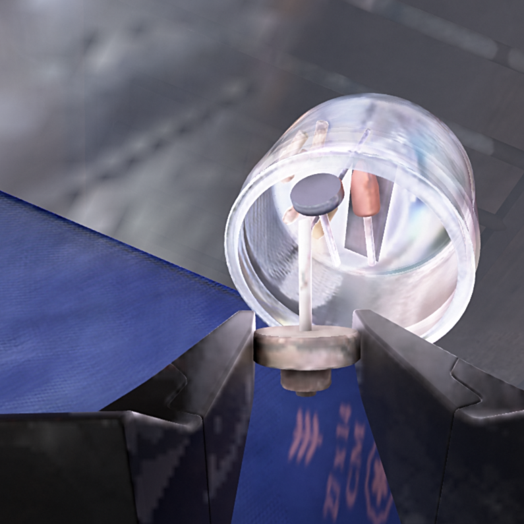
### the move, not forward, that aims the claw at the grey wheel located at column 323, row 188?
12 mm to the right / 26 mm up

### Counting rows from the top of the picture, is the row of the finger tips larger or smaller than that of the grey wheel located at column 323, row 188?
larger

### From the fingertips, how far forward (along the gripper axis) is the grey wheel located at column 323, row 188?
53 mm

